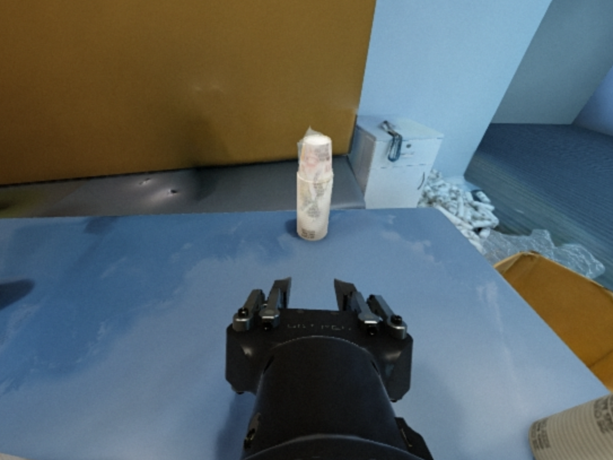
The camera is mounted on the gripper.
(1) Point (x=294, y=284) within 0.058 m of the fingers' ends? Return a boolean.
Solution: False
(2) What left-right shift would put the TCP in line with point (x=478, y=345)?
Solution: 0.197 m right
(3) Is point (x=518, y=314) sitting left or right of the fingertips?
Solution: Right
(4) As viewed from the wrist camera, by how much is point (x=478, y=345) above or below the gripper's line?
Solution: 0.089 m down
(5) Robot self-check: advance 0.06 m in gripper direction; still short of point (x=478, y=345)? Return a boolean.
Solution: False
